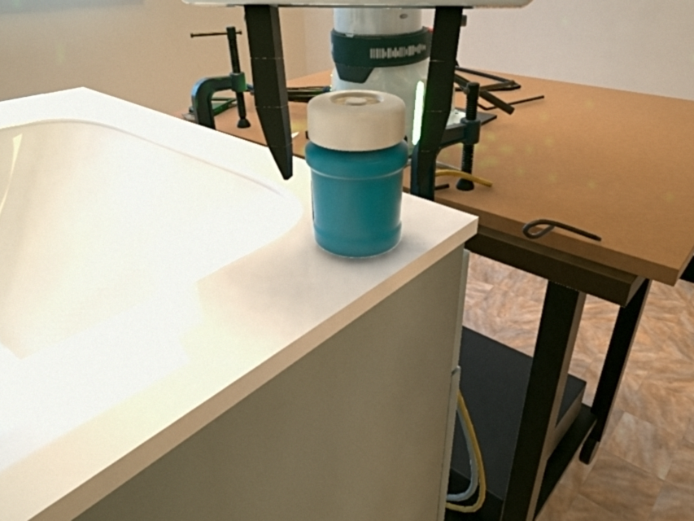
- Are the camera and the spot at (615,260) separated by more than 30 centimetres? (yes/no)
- yes
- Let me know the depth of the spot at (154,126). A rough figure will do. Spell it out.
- sixty centimetres
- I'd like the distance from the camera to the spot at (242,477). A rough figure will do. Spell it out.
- twenty-nine centimetres
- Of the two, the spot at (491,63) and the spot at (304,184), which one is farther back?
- the spot at (491,63)
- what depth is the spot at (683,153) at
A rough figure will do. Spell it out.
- sixty-eight centimetres
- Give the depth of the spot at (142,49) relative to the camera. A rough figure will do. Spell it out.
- two hundred five centimetres
